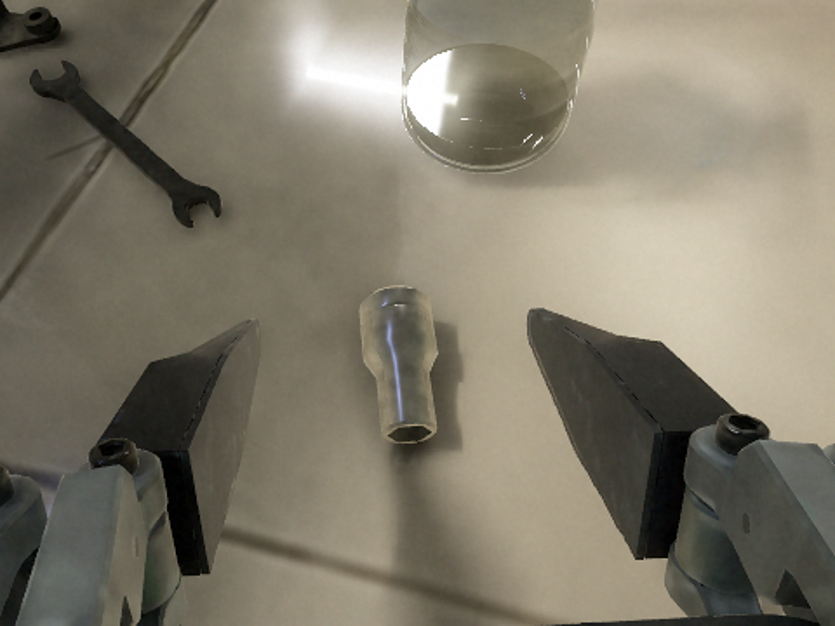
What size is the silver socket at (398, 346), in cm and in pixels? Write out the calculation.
Real size ≈ 4.4 cm
Opposite edges: (390, 287), (413, 443)
Size in pixels = √((413 - 390)² + (443 - 287)²) = 158 px
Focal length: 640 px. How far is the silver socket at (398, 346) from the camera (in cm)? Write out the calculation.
Distance = focal length · real size / size in pixels = 640 · 4.4 / 158 = 17.8 cm
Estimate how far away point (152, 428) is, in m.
0.084
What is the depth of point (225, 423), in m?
0.100
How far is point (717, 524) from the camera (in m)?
0.072
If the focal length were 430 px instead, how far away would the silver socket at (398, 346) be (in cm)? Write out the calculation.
Distance = focal length · real size / size in pixels = 430 · 4.4 / 158 = 12.0 cm
